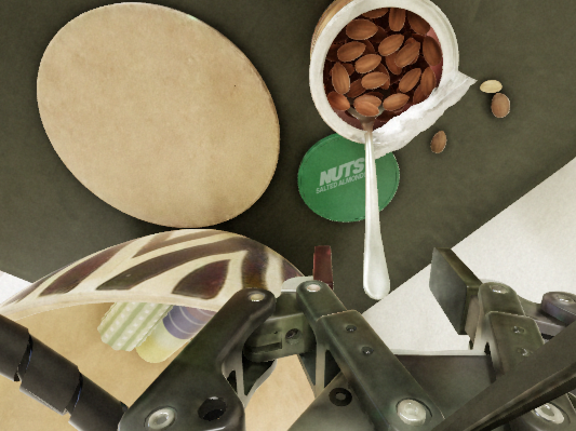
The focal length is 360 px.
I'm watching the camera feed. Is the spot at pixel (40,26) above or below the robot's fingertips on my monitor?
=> above
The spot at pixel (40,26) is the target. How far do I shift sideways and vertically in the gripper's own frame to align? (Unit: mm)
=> 217 mm left, 122 mm up
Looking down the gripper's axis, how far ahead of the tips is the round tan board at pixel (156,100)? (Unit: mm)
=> about 129 mm
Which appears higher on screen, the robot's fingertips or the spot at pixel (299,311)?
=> the robot's fingertips
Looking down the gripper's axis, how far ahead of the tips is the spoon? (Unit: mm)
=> about 40 mm
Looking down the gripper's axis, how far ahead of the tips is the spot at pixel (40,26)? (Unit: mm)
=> about 123 mm
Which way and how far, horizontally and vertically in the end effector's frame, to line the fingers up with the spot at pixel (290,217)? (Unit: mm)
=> 52 mm left, 33 mm down
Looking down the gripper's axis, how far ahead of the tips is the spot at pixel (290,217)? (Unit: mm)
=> about 173 mm
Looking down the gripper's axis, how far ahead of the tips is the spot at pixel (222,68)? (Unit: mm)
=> about 122 mm
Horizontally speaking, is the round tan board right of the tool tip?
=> no
